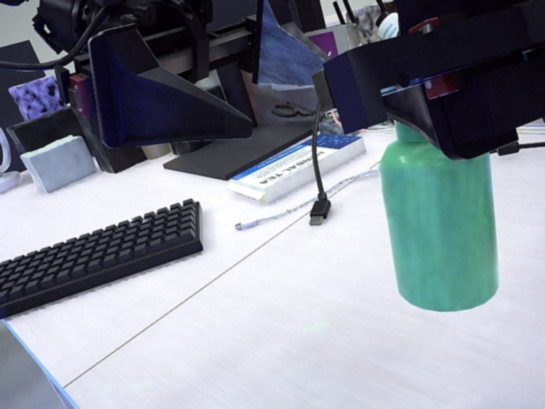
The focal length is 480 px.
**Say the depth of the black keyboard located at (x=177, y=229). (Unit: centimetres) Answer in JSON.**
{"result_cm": 58.9}

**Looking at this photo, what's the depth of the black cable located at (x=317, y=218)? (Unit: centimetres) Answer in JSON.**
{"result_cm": 54.3}

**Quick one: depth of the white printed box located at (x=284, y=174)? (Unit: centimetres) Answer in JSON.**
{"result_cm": 65.7}

